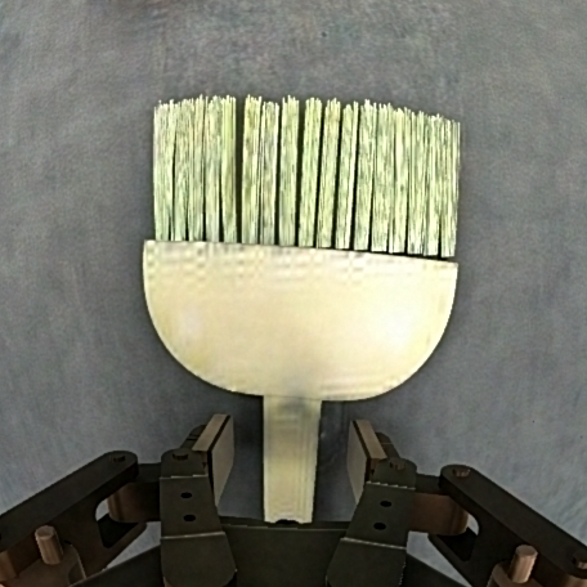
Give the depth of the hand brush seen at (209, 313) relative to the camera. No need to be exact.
~14 centimetres
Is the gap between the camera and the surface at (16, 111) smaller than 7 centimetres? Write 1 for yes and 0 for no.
0
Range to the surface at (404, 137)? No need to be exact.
~14 centimetres
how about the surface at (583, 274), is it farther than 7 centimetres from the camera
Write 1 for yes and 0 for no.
1
